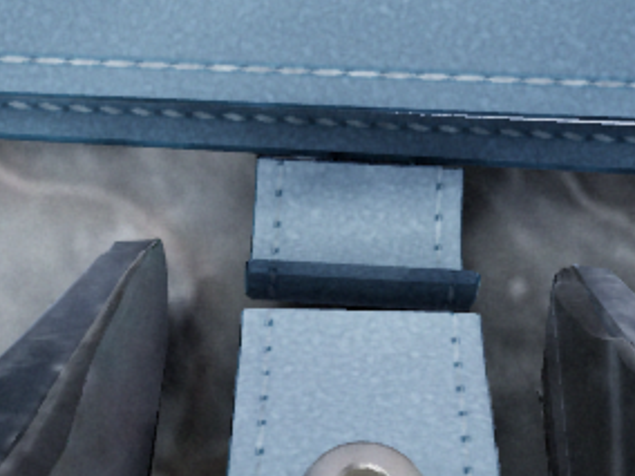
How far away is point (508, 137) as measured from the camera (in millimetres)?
159

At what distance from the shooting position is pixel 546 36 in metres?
0.14

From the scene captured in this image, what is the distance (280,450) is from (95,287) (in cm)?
2.2

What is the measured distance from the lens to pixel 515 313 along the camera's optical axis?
6.22 inches

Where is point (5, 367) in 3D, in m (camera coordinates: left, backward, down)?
(0.022, -0.111, 0.009)

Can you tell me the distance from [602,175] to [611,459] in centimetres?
4.6

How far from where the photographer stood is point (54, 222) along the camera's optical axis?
0.525ft

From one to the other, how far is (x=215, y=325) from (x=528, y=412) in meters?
0.03

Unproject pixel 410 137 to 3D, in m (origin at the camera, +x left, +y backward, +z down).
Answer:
(-0.009, -0.159, -0.010)

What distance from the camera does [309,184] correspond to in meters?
0.16

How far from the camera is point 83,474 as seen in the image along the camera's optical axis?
0.11m

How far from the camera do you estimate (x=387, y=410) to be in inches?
4.97

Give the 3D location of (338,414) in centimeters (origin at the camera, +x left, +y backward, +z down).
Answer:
(-0.2, -12.6, 1.4)

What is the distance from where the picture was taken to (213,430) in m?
0.15

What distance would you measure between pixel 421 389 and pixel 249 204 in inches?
1.53

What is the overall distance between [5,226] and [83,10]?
29mm

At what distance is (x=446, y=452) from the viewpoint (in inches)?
4.80
